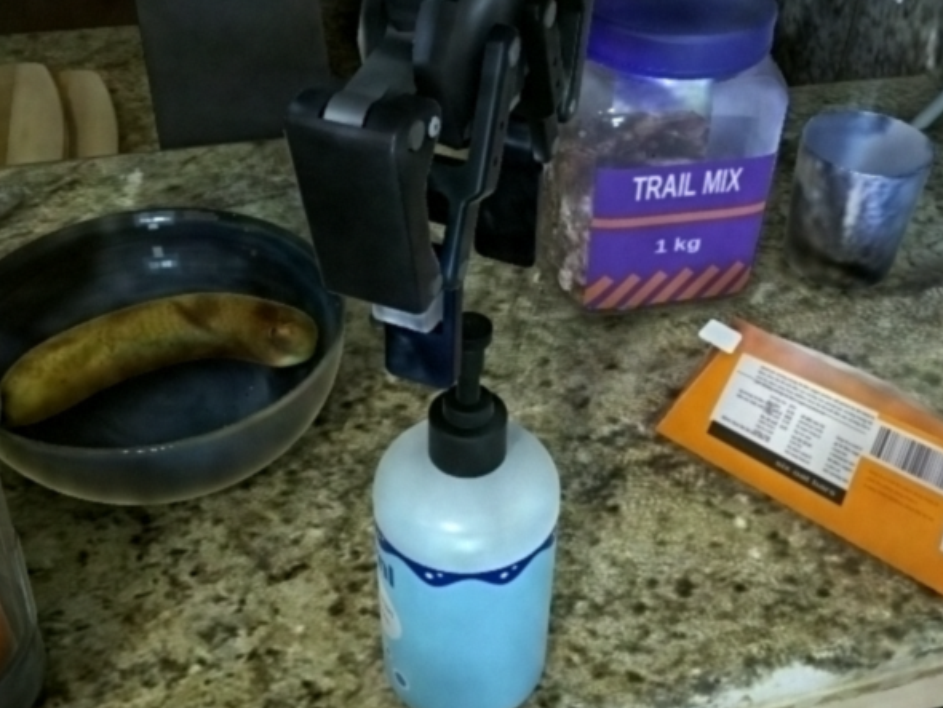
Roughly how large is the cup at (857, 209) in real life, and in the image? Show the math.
Actual size ≈ 11.0 cm
Edge pixels: (844, 289), (873, 112)
Apparent size = sqrt((873 - 844)^2 + (289 - 112)^2) = 179 px
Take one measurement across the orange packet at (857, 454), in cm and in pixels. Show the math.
Actual size ≈ 7.7 cm
Edge pixels: (818, 523), (895, 388)
Apparent size = sqrt((895 - 818)^2 + (523 - 388)^2) = 155 px
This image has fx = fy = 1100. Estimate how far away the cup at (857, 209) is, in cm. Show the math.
Distance from the camera = focal length * actual size / apparent size = 1100 * 11.0 / 179 = 67.6 cm
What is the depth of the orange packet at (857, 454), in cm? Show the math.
Distance from the camera = focal length * actual size / apparent size = 1100 * 7.7 / 155 = 54.6 cm
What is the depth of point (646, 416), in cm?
58.4
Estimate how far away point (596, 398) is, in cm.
59.2
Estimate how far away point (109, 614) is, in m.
0.474
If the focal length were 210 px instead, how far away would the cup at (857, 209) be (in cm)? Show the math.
Distance from the camera = focal length * actual size / apparent size = 210 * 11.0 / 179 = 12.9 cm
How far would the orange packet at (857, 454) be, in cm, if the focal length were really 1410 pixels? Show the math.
Distance from the camera = focal length * actual size / apparent size = 1410 * 7.7 / 155 = 70.0 cm
